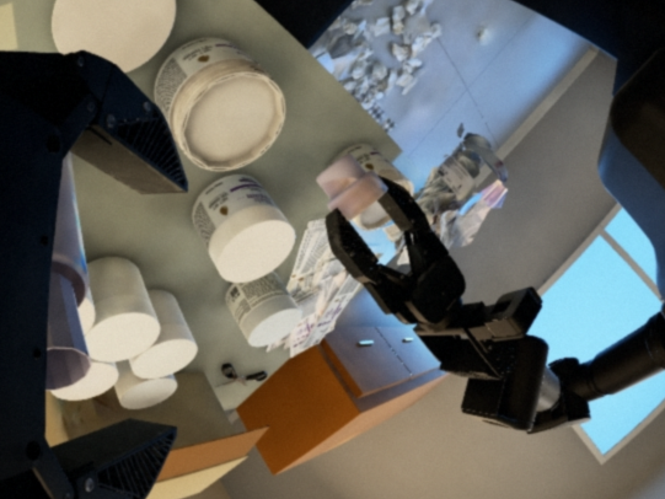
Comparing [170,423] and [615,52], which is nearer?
[615,52]

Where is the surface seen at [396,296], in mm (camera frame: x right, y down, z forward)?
(68, 50, 403)

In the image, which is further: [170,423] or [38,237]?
[170,423]

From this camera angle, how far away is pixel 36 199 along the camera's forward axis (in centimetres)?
6.4

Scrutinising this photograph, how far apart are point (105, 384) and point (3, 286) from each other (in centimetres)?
49.0

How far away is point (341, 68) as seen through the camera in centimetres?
129.6

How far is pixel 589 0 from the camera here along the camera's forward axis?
0.297 m

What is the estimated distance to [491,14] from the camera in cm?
152.2

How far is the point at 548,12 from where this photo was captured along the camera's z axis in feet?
1.258

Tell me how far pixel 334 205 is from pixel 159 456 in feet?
0.965

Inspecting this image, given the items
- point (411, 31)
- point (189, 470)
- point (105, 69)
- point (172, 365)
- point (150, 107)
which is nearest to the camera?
point (105, 69)

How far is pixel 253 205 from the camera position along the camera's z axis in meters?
0.420

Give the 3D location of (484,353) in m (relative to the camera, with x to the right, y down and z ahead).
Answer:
(0.164, 0.112, 0.381)

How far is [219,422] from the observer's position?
695mm

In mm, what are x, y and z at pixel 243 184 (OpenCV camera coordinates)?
(-104, -76, 441)

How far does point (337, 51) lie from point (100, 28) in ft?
3.822

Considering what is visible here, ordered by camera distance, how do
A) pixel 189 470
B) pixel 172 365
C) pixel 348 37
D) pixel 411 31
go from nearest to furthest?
pixel 172 365 < pixel 189 470 < pixel 348 37 < pixel 411 31

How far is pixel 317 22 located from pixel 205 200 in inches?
26.85

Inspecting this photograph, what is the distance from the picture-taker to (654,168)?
0.220m

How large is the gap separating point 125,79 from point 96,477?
13.3 cm

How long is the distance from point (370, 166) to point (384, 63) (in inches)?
45.03

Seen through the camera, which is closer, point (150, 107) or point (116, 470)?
point (116, 470)

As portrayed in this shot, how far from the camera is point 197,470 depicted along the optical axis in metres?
0.566
